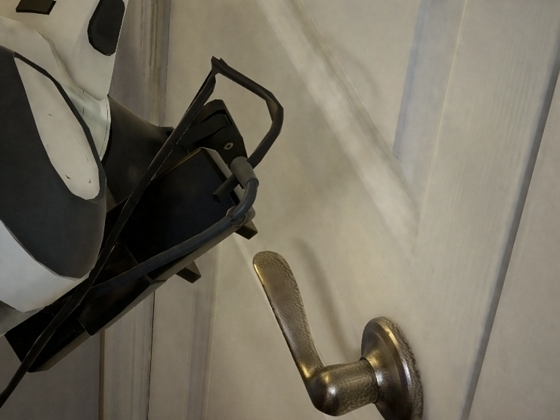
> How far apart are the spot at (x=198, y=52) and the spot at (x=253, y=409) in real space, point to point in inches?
10.7in
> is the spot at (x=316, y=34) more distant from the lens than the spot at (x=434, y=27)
yes
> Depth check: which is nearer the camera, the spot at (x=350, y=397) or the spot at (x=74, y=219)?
the spot at (x=74, y=219)
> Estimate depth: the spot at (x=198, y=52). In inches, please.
49.4in
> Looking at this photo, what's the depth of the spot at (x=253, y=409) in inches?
52.2in
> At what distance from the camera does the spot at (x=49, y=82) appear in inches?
30.1in
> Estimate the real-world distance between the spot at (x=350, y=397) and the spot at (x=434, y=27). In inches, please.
9.0in
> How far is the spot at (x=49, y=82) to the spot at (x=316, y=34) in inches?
12.5in
